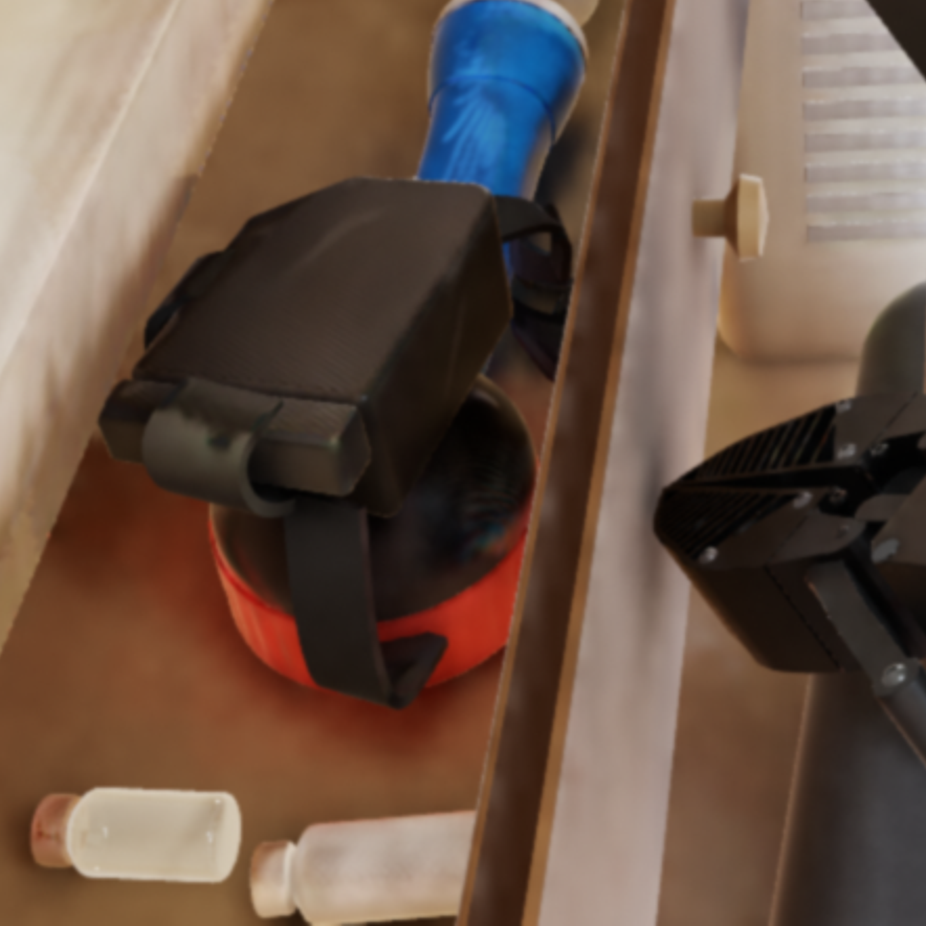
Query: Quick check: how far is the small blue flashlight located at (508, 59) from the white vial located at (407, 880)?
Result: 250 millimeters.
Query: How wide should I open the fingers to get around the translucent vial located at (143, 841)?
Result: 18 millimeters.
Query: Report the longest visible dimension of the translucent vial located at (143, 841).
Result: 44 millimeters.
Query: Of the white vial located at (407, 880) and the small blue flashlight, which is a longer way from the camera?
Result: The small blue flashlight.
